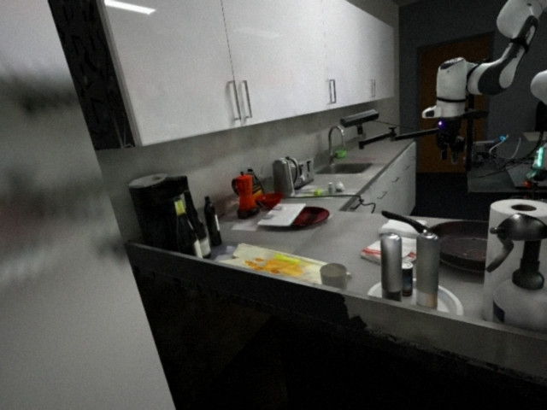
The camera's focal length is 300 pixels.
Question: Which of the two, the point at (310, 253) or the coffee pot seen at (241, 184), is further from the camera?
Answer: the coffee pot seen at (241, 184)

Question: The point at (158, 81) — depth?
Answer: approx. 1.03 meters

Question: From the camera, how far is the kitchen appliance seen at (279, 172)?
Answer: approx. 1.86 meters

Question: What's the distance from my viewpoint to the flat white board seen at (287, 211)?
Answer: approx. 1.58 meters

